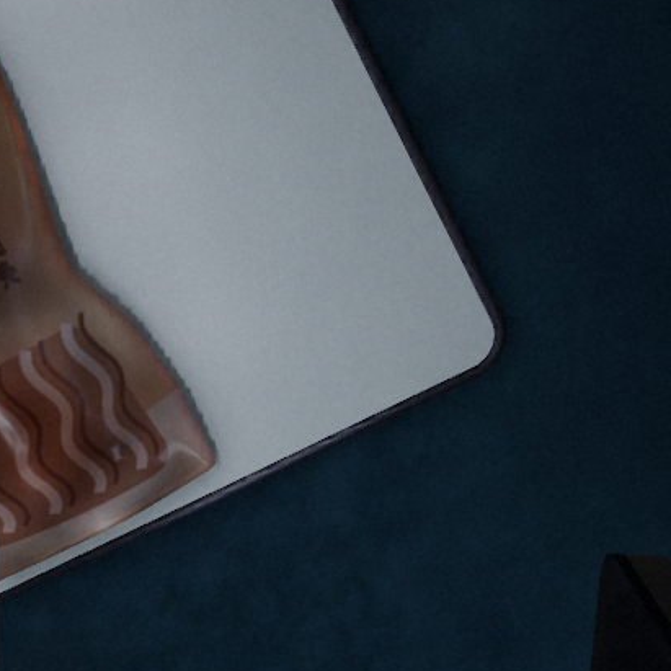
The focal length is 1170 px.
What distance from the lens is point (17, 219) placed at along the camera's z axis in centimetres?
34.9

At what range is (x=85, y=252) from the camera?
36.6 centimetres

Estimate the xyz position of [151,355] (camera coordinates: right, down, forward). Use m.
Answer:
(-0.058, 0.006, 0.366)

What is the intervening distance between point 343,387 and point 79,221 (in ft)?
0.324

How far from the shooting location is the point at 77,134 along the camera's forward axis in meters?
0.357

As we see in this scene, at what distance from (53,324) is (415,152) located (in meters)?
0.122

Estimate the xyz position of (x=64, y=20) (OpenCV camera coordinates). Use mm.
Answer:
(-81, -94, 349)

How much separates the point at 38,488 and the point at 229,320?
0.078m

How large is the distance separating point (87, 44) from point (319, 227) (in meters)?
0.089

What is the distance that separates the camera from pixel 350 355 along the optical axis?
0.374m

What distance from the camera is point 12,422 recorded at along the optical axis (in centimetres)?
34.3

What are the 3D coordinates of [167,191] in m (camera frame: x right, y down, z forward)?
(-0.052, -0.044, 0.361)

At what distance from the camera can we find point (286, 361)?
0.374 meters

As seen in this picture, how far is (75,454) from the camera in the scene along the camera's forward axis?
1.150 ft

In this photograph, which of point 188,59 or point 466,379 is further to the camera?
point 466,379

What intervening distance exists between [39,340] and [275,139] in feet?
0.307

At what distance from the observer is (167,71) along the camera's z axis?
35.2 centimetres

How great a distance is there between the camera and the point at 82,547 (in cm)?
39.0

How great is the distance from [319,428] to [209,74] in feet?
0.384

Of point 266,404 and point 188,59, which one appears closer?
point 188,59
